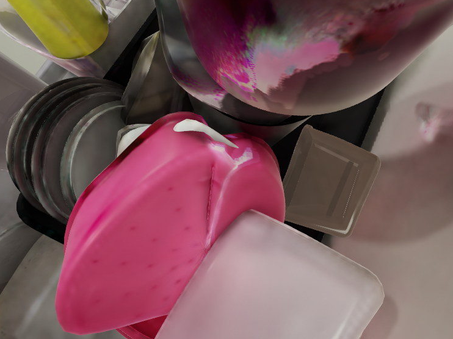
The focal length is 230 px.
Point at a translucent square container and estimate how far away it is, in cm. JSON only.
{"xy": [336, 191], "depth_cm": 25.0}
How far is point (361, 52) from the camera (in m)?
0.10
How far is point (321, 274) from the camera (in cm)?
15.8
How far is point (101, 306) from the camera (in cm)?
15.8
